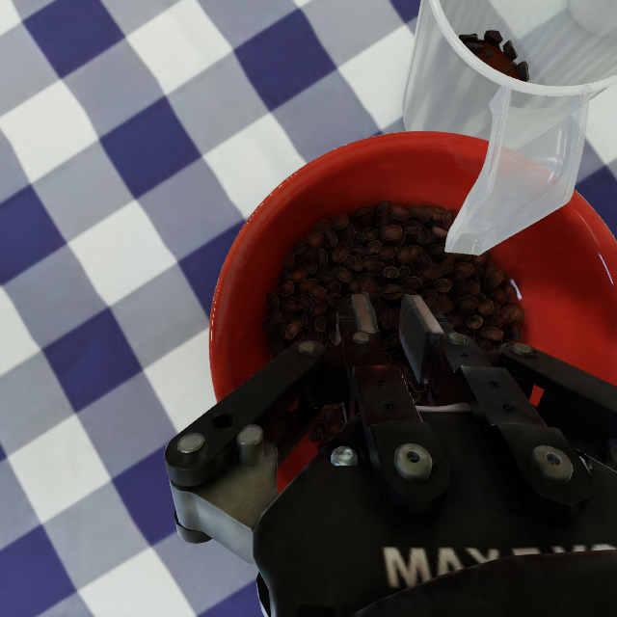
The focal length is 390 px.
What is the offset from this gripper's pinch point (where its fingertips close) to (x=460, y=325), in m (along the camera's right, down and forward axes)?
(0.039, 0.006, 0.010)

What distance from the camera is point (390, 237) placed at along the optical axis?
179 millimetres

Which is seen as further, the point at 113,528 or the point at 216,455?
the point at 113,528

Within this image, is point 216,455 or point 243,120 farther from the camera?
point 243,120

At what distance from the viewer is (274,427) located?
104 millimetres

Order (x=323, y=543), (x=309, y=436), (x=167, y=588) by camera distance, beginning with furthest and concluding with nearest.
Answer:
(x=167, y=588), (x=309, y=436), (x=323, y=543)

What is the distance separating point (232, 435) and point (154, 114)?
195 mm

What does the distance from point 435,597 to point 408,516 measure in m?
0.03

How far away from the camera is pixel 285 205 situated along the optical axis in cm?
15.3

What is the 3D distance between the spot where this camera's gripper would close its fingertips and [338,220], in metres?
0.05

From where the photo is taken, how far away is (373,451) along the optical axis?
78 millimetres

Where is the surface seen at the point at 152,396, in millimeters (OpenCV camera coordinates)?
(-82, 47, 204)

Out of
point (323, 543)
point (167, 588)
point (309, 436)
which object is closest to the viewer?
point (323, 543)

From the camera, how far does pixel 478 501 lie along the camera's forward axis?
74 millimetres

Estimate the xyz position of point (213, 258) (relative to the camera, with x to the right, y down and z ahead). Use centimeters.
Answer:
(-5.1, -2.6, 20.6)

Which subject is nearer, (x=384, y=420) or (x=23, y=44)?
(x=384, y=420)

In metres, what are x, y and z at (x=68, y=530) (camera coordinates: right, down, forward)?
(-0.126, 0.116, 0.203)

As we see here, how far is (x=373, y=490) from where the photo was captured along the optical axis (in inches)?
2.99

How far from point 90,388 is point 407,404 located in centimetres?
18.2

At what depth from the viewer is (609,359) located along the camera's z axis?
5.88 inches

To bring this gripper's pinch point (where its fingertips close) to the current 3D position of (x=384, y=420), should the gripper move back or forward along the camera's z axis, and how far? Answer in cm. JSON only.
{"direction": "back", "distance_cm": 8.7}

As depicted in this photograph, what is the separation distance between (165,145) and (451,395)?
0.19 meters

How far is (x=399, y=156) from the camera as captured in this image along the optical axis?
0.15m

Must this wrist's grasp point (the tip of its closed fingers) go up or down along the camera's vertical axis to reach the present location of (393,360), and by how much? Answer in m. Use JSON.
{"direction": "down", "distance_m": 0.022}

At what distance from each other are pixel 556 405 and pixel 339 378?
61 mm

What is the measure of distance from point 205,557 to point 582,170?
0.28 meters

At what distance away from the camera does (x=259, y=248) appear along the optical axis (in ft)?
0.51
